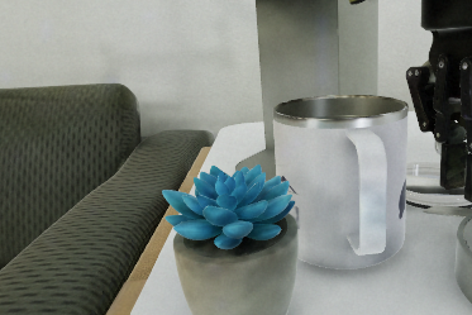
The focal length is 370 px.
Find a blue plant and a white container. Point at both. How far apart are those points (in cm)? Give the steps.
Blue plant: pixel (237, 271), depth ~ 15.6 cm
White container: pixel (365, 166), depth ~ 18.2 cm
Gap in the image plane ~ 7.3 cm
Depth gap = 18.2 - 15.6 = 2.6 cm
Distance = sqrt(gap in the image plane**2 + depth gap**2) = sqrt(7.3**2 + 2.6**2) = 7.7 cm
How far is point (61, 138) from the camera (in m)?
0.677
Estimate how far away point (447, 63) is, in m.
0.274
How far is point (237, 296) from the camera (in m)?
0.159
